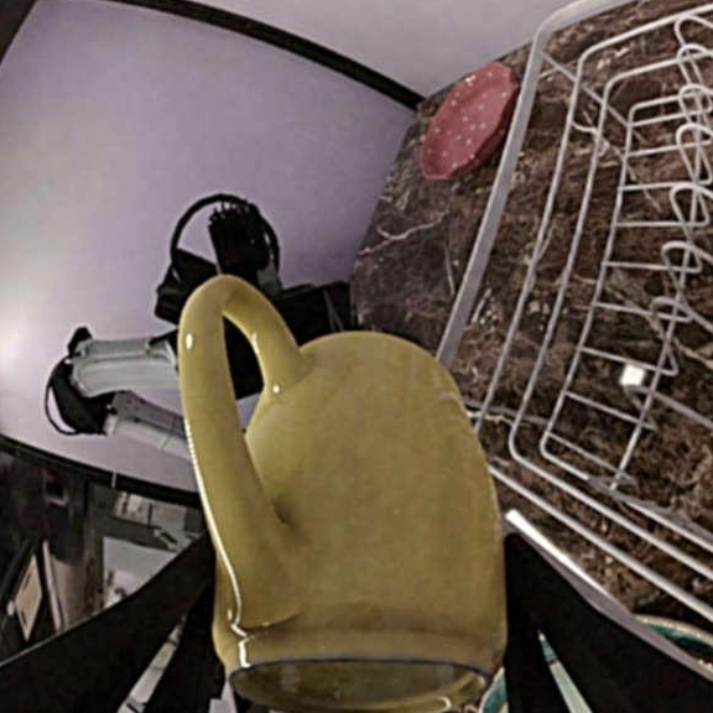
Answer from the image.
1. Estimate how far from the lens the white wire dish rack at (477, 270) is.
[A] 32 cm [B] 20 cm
[B] 20 cm
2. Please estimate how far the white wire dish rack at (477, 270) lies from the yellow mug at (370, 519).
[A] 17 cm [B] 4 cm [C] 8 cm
[A] 17 cm
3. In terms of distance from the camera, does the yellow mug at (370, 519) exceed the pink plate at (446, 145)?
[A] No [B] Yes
[A] No
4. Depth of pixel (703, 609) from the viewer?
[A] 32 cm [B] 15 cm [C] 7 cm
[C] 7 cm
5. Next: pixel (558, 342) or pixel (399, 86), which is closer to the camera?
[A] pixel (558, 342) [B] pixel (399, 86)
[A] pixel (558, 342)
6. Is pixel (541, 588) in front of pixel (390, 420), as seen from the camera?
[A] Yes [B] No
[A] Yes
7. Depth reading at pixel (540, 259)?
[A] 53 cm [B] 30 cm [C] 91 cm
[B] 30 cm
